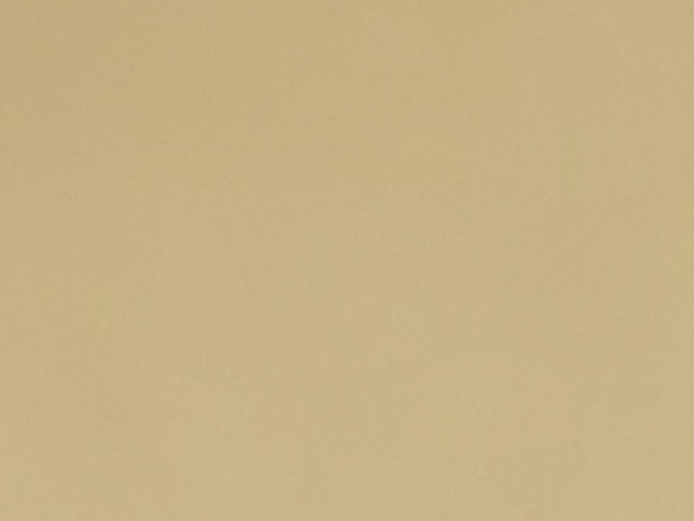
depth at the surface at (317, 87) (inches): 1.1
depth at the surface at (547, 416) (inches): 1.2
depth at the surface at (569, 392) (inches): 1.2
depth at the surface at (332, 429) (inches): 1.2
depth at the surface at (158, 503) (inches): 1.3
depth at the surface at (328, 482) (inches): 1.3
